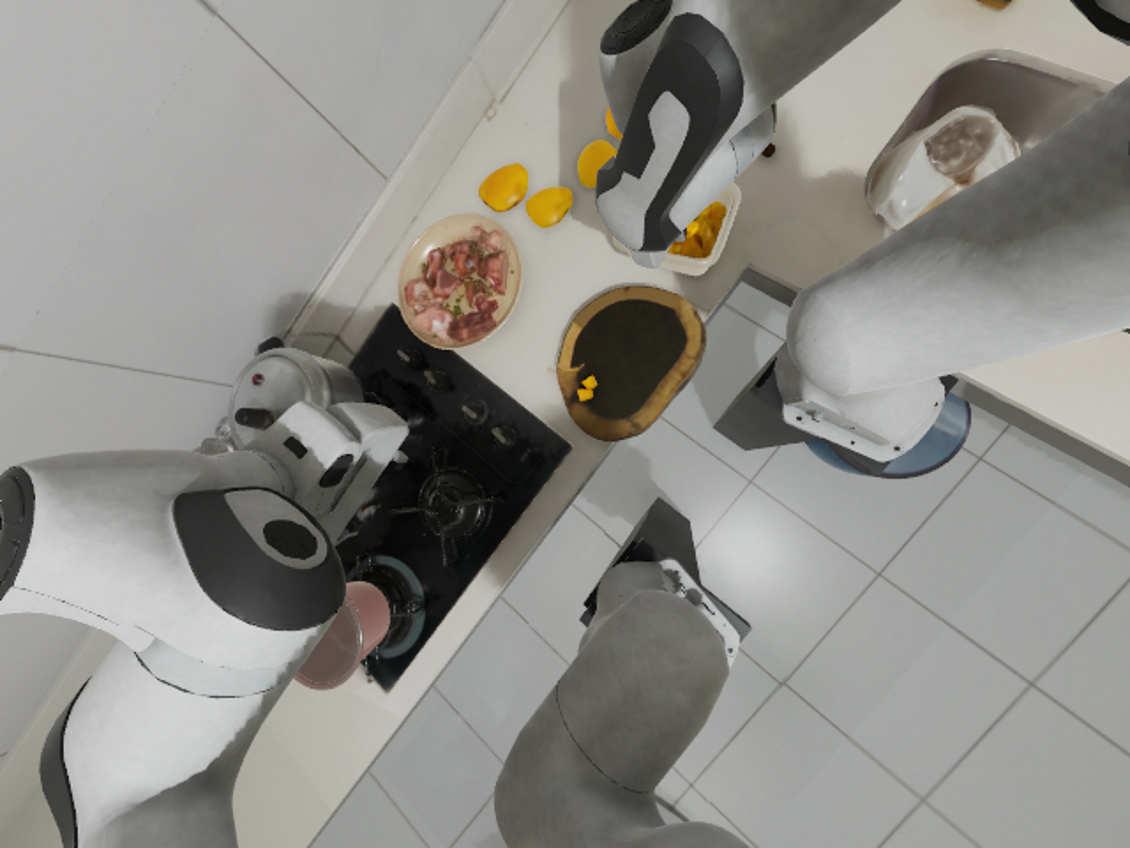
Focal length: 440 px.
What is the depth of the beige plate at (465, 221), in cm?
83.4
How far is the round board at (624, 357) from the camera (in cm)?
71.3
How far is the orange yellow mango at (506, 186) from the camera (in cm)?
82.2
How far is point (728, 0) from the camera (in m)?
0.213
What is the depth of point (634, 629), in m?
0.352
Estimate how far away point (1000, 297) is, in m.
0.241
